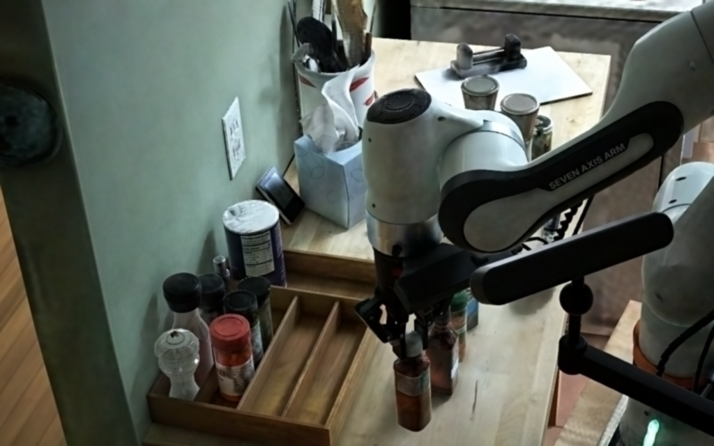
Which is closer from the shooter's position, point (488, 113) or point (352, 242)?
point (488, 113)

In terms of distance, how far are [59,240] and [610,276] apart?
186.2cm

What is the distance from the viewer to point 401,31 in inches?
119.92

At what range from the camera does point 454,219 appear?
1228 millimetres

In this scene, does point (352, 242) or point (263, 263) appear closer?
point (263, 263)

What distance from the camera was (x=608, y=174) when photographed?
3.985ft

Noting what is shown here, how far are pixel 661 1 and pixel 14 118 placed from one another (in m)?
1.696

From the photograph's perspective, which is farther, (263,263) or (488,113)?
(263,263)

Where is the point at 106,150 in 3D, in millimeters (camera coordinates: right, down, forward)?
(-300, -86, 1460)

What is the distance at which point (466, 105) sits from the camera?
203.3 centimetres

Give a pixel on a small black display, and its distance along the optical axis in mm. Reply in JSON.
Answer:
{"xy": [268, 186], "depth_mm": 2029}

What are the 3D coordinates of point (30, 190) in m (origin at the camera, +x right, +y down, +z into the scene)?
(-0.381, -0.038, 1.422)

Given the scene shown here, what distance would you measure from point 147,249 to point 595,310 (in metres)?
1.739

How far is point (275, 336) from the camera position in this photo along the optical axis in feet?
5.756

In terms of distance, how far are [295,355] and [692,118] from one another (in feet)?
2.500

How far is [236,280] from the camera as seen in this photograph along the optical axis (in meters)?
1.853

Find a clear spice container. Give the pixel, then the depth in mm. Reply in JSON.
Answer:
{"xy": [183, 388], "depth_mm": 1657}

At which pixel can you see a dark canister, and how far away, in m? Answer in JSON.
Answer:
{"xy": [251, 241], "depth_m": 1.802}

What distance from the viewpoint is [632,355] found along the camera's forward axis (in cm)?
188.6

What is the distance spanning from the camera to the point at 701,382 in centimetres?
157.1
